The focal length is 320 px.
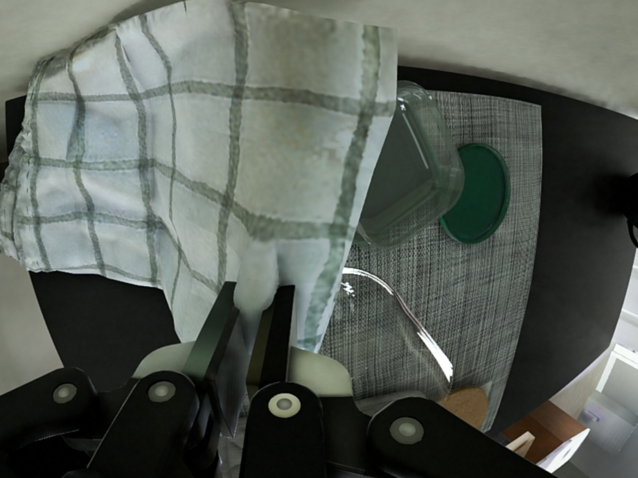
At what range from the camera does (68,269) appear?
0.158 m

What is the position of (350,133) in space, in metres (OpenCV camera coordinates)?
(0.008, -0.028, 0.083)

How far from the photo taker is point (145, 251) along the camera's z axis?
164 millimetres

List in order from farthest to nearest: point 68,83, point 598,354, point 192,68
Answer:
point 598,354 > point 68,83 > point 192,68

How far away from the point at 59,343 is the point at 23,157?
14.5cm

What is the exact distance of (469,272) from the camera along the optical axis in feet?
0.895

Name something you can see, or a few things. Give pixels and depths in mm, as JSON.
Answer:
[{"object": "white checked towel", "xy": [287, 136], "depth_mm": 87}]

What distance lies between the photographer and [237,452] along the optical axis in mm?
241

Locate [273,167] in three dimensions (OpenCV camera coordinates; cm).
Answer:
(-1.3, -2.0, 8.9)

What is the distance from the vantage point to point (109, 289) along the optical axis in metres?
0.187

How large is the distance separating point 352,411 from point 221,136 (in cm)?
8.6

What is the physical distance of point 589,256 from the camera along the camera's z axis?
357 mm

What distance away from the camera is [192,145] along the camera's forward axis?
102mm

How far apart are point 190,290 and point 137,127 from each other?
0.275 ft

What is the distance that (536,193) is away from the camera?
0.910ft

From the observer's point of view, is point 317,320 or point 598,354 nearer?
point 317,320

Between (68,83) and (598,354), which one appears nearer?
(68,83)

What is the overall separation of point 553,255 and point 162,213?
39.9 cm
